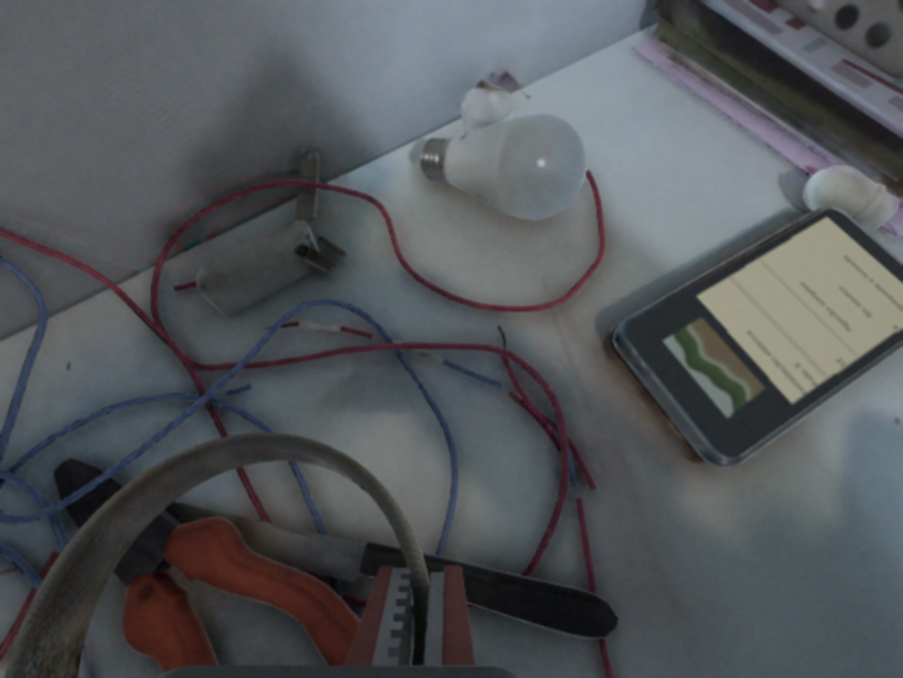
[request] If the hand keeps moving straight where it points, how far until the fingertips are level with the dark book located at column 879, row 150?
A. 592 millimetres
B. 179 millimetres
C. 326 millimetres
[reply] B
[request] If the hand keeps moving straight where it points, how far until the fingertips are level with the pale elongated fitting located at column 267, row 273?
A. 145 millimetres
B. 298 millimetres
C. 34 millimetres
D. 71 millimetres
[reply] A
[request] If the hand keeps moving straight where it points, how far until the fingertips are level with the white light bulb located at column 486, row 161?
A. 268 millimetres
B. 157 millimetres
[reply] B
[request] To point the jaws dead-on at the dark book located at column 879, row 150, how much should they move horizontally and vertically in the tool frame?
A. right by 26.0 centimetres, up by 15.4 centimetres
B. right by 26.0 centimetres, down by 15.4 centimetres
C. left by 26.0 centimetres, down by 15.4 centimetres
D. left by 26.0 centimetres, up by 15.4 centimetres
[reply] A
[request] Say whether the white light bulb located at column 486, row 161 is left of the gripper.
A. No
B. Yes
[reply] A
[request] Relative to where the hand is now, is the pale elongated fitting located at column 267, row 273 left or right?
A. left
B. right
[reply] A
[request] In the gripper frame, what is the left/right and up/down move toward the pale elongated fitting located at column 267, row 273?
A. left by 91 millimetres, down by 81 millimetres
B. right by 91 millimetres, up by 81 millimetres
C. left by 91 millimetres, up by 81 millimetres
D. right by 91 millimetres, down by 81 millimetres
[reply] C
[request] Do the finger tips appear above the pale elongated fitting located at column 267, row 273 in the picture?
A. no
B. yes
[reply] A
